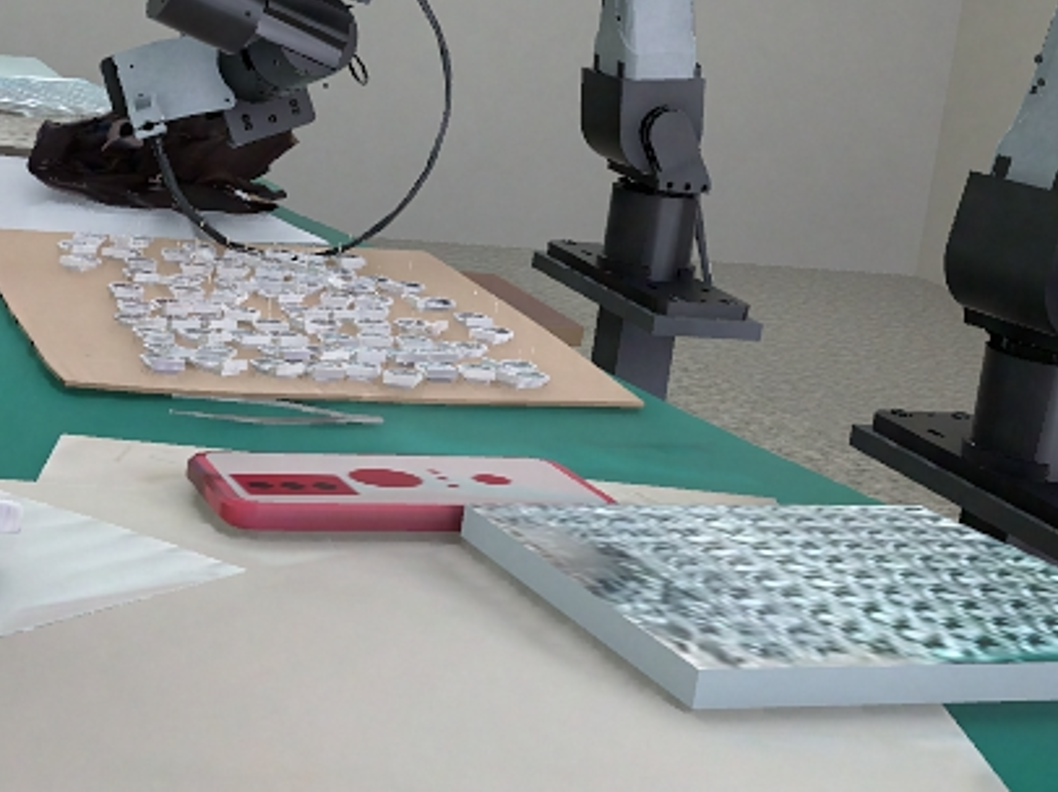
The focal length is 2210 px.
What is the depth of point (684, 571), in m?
0.779
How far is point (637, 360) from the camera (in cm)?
153.3
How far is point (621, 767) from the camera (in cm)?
61.9
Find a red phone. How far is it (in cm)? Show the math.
Position in the image: (311, 491)
Edges: (198, 490), (609, 497)
Apparent size = √((609 − 198)² + (497 − 490)²) = 411 px
Actual size ≈ 16.7 cm
Distance = focal length × actual size / apparent size = 2210 × 16.7 / 411 = 89.8 cm
